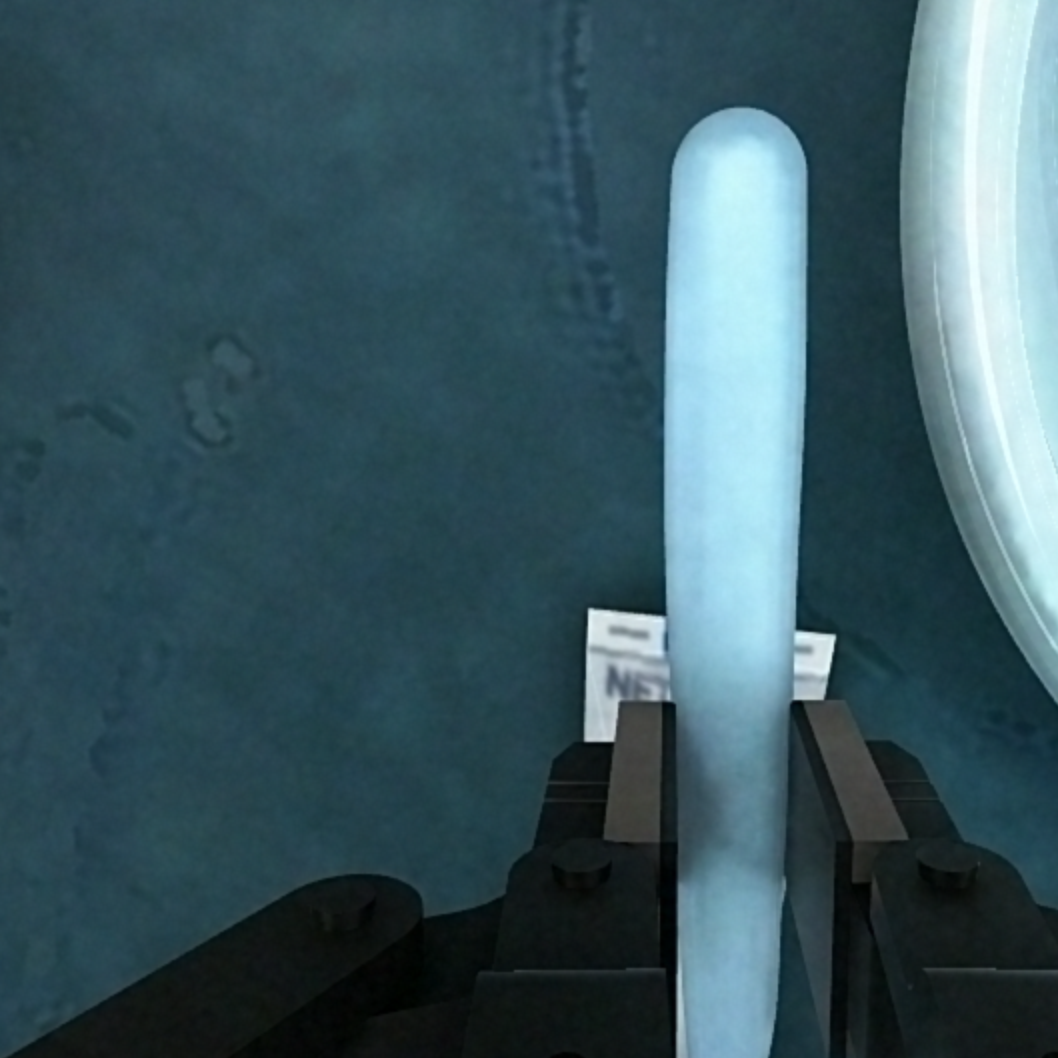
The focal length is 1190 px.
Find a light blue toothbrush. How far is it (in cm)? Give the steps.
Position in the image: (737, 615)
Opposite edges: (668, 636), (794, 636)
Apparent span = 794 - 668 = 126 px
Real span: about 1.4 cm
Distance = focal length * real span / apparent span = 1190 * 1.4 / 126 = 13.2 cm
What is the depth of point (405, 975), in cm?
8.9
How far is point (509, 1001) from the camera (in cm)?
7.3
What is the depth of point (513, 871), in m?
0.098
